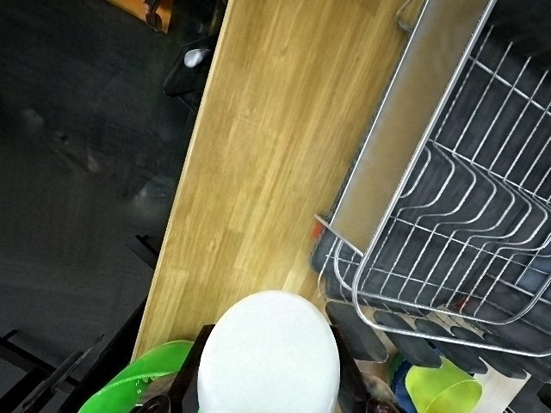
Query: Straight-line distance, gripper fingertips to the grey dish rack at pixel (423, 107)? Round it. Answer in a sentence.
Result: Measured at the fingertips, my distance to the grey dish rack is 7 inches.
